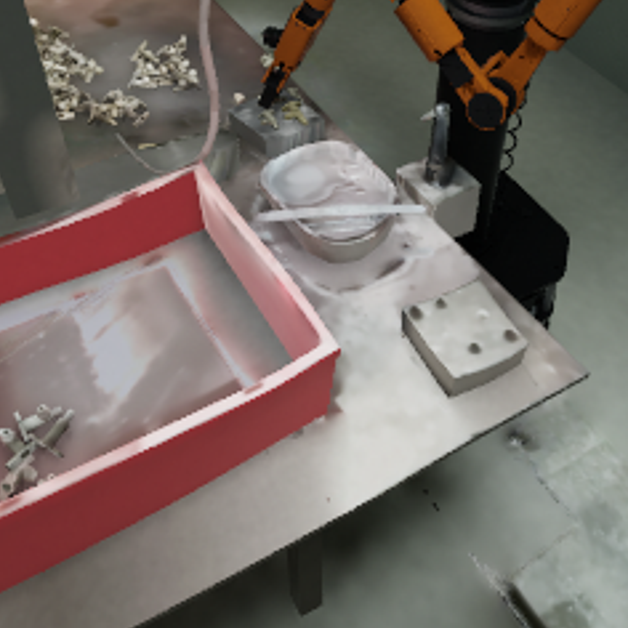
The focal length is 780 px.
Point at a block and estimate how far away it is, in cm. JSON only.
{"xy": [485, 339], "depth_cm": 108.0}
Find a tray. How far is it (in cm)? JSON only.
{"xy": [365, 184], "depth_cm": 130.7}
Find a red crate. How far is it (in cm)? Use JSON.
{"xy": [113, 278], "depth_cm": 114.9}
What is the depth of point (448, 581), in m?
1.671
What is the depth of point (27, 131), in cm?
111.5
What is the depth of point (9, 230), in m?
1.181
